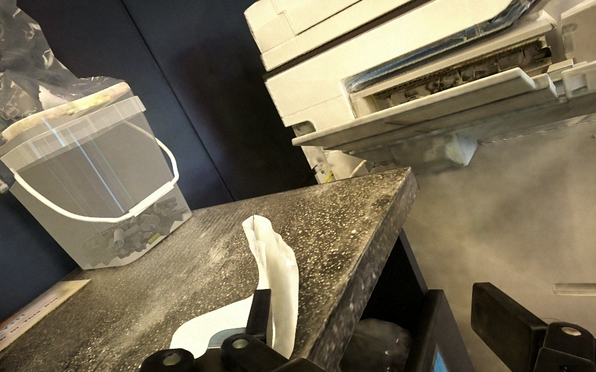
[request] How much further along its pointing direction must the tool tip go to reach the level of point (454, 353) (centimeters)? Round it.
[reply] 28 centimeters
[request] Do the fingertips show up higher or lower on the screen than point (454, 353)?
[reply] Higher
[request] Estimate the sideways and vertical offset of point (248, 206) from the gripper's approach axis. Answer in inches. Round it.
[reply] 4 inches left; 2 inches down
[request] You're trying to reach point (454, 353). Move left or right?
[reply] Right
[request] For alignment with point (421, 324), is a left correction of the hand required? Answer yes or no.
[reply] No
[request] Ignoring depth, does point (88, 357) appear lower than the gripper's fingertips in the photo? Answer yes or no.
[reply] Yes
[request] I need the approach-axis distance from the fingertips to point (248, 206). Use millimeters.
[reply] 407 millimeters
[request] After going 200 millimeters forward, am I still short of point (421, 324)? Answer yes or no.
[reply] Yes
